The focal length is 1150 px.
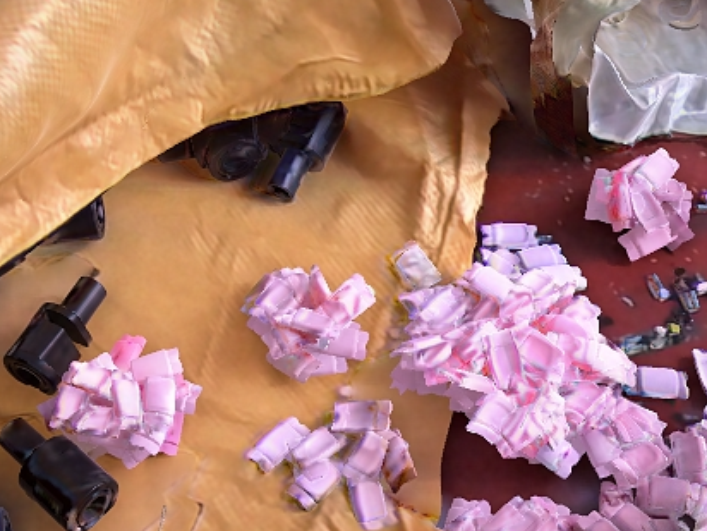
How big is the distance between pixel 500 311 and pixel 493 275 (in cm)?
1.8

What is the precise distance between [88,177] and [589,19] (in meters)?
0.224

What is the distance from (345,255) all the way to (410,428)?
0.095 meters

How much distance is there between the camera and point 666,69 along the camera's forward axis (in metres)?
0.602

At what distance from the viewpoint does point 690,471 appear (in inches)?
18.22

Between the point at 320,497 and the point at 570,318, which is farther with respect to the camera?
the point at 570,318

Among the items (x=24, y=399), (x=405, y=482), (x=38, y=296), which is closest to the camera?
(x=405, y=482)

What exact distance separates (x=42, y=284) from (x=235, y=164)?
110 millimetres

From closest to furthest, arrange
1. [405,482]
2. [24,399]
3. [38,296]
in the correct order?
[405,482], [24,399], [38,296]

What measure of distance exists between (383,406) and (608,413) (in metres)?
0.091

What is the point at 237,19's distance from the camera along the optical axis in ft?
1.725

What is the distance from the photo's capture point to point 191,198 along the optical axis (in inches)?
21.79

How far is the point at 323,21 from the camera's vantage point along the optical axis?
1.731 ft

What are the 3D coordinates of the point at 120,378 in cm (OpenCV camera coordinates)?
(-9.5, 4.7, 46.6)

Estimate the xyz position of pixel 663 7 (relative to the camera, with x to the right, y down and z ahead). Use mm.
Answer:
(164, -136, 625)

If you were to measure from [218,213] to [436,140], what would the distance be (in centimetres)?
11.2

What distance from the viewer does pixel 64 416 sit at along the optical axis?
46.0 cm

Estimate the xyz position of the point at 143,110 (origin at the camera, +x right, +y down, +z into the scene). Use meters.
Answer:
(-0.094, -0.069, 0.511)

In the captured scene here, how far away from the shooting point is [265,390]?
0.492 metres

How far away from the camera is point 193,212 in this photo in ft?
1.798

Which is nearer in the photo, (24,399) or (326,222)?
(24,399)

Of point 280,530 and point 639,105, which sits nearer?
point 280,530

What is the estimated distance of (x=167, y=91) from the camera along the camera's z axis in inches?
20.26
